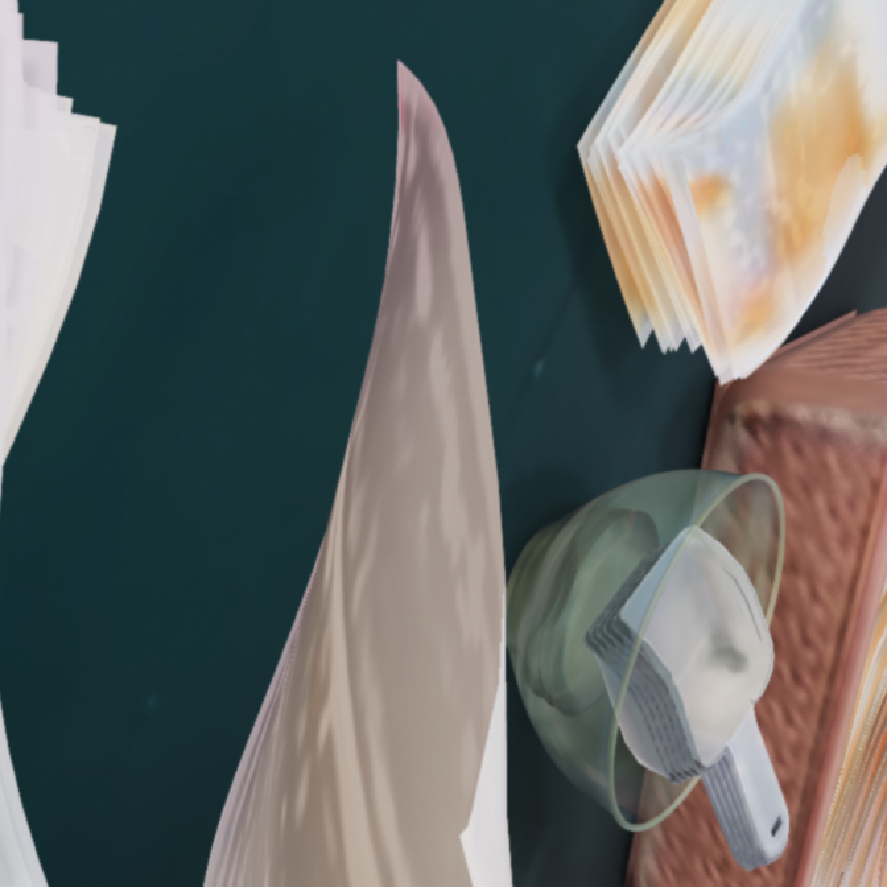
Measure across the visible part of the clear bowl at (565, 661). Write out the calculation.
Actual span ~ 10.5 cm
Edges: (561, 772), (699, 468)
Span in pixels = sqrt((699 - 561)**2 + (772 - 468)**2) = 334 px
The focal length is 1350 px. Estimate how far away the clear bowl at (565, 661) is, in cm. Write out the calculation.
Depth = focal length * actual span / span in pixels = 1350 * 10.5 / 334 = 42.4 cm
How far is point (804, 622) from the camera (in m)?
0.55
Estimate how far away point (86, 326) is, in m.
0.27
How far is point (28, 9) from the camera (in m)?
0.24
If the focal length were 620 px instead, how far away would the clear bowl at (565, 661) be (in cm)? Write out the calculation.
Depth = focal length * actual span / span in pixels = 620 * 10.5 / 334 = 19.5 cm
